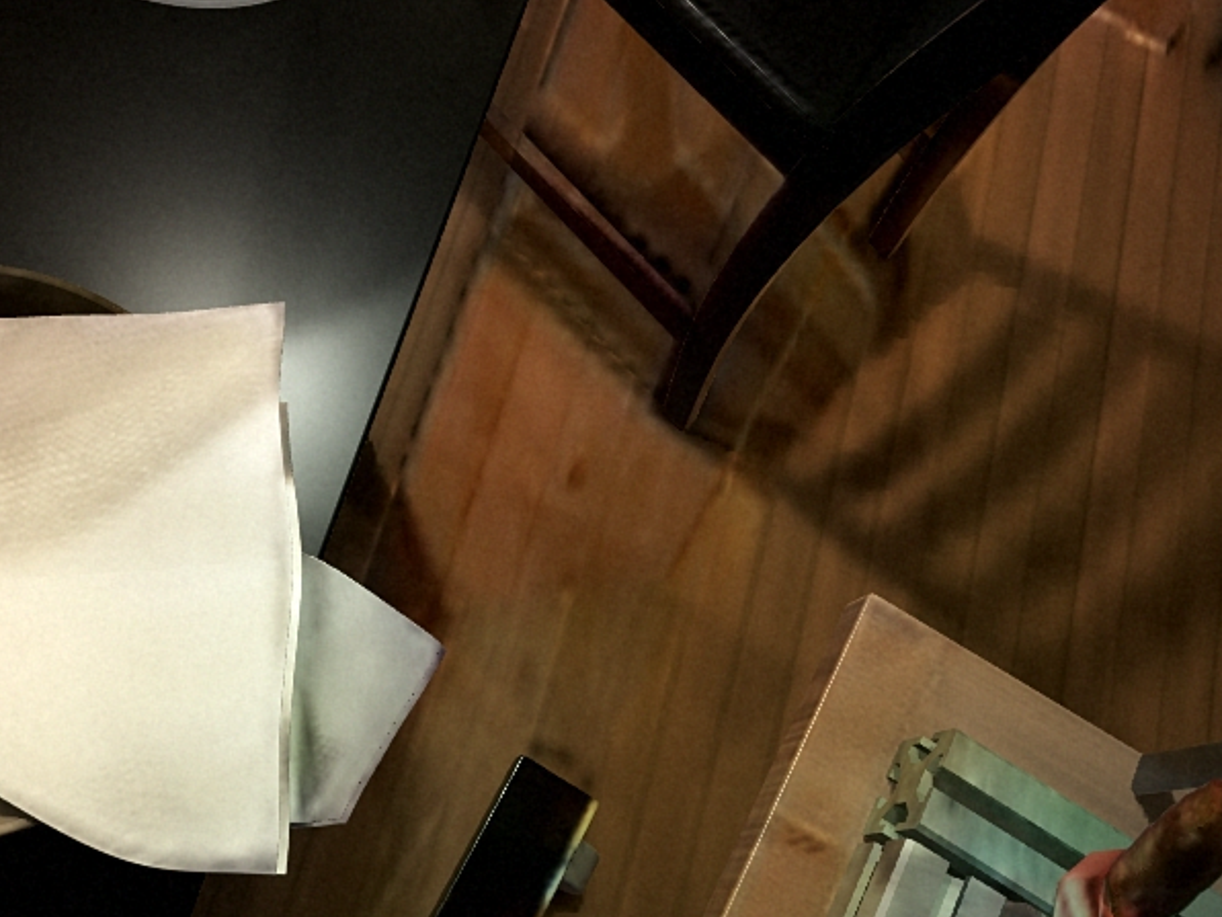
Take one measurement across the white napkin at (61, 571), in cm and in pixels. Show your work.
True size: about 14.9 cm
Endpoints: (59, 316), (64, 834)
Apparent size = sqrt((64 - 59)^2 + (834 - 316)^2) = 518 px
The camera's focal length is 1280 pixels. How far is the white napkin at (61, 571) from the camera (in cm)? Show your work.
Depth = focal length * true size / apparent size = 1280 * 14.9 / 518 = 36.8 cm
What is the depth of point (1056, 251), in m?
1.493
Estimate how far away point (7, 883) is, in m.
0.378
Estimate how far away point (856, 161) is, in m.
0.919
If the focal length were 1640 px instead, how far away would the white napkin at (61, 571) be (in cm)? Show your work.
Depth = focal length * true size / apparent size = 1640 * 14.9 / 518 = 47.2 cm
